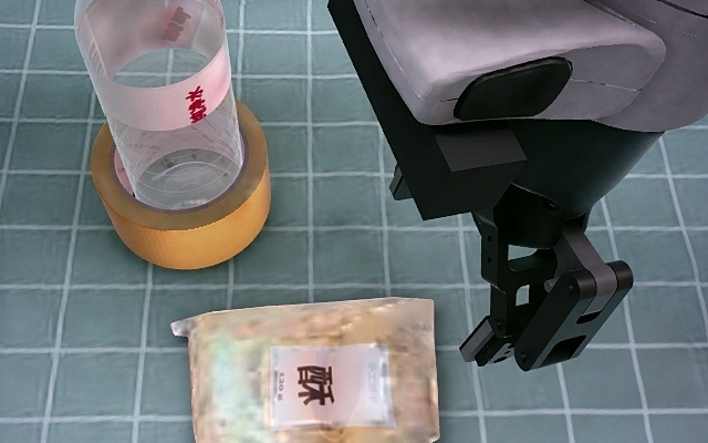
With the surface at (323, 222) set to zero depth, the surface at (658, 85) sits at -266 mm.
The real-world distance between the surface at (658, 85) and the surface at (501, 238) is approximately 104 mm.
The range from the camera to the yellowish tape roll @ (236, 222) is 449 mm.
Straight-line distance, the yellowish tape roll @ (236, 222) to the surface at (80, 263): 102 mm.
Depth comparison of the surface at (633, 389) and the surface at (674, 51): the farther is the surface at (633, 389).
